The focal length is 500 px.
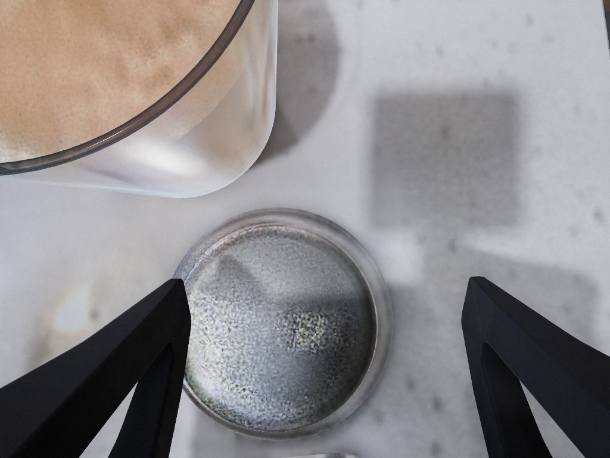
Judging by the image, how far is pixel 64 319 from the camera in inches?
6.16

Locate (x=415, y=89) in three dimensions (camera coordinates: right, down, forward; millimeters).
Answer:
(35, -44, 158)

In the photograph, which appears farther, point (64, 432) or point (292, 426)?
point (292, 426)

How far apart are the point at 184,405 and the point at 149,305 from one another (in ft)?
0.229

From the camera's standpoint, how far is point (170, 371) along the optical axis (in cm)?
10.4

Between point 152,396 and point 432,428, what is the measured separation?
0.295ft

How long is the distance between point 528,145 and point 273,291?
0.300 feet

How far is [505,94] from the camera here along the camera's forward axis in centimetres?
15.7

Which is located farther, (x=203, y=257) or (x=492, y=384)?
(x=203, y=257)

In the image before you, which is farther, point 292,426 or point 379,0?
point 379,0

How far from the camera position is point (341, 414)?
5.86 inches

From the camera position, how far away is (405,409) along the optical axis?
15.2 cm

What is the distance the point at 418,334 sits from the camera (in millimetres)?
153

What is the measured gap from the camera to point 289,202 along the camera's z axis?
0.514 feet

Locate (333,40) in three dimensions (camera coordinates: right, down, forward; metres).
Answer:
(0.009, -0.060, 0.160)

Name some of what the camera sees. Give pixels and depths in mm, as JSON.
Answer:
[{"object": "round steel lid", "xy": [280, 318], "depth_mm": 140}]

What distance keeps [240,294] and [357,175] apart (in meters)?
0.052

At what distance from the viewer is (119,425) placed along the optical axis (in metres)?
0.154
